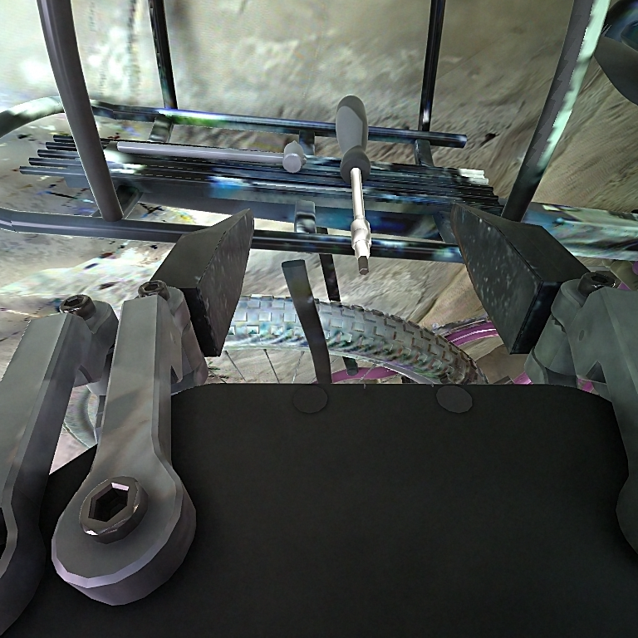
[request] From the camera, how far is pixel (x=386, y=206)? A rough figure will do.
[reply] Approximately 22 centimeters
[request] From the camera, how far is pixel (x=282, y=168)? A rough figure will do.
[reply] Approximately 23 centimeters
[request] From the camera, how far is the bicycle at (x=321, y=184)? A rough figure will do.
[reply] Approximately 22 centimeters
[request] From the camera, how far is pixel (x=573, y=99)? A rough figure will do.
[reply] Approximately 12 centimeters
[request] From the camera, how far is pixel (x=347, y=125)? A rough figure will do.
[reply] Approximately 23 centimeters
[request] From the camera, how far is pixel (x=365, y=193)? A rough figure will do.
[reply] Approximately 22 centimeters
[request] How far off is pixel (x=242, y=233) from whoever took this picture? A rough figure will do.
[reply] Approximately 11 centimeters
